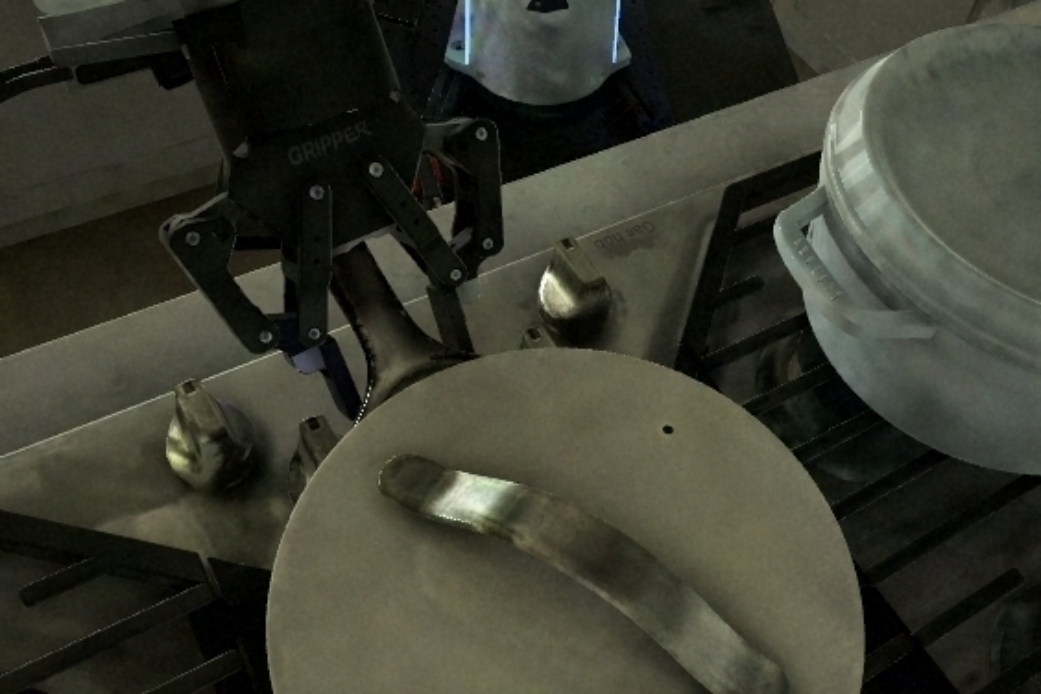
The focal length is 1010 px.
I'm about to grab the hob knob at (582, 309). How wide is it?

4.4 cm

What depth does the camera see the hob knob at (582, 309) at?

58.6 cm

